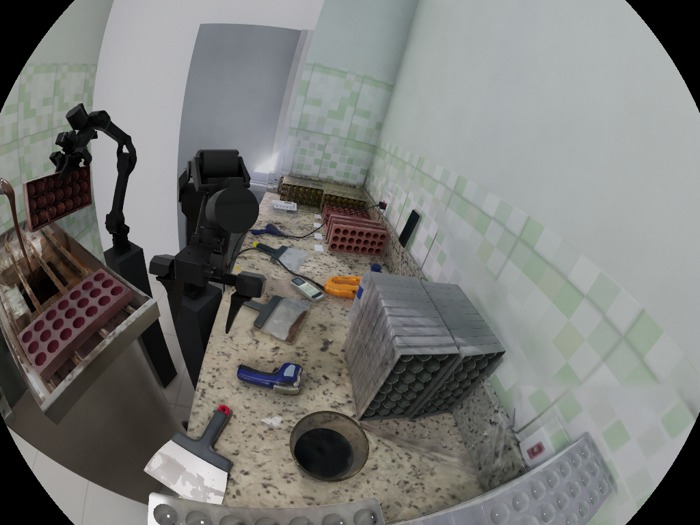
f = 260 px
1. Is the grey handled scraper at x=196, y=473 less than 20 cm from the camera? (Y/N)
N
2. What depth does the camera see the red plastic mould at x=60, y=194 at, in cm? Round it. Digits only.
40
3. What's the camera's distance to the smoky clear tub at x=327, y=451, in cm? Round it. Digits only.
44
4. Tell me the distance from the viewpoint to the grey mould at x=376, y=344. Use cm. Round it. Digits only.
53
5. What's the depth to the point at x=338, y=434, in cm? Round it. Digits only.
49
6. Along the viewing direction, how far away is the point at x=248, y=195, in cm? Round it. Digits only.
29
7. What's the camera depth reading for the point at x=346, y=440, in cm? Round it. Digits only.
48
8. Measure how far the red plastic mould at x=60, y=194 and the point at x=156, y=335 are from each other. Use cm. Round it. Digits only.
91
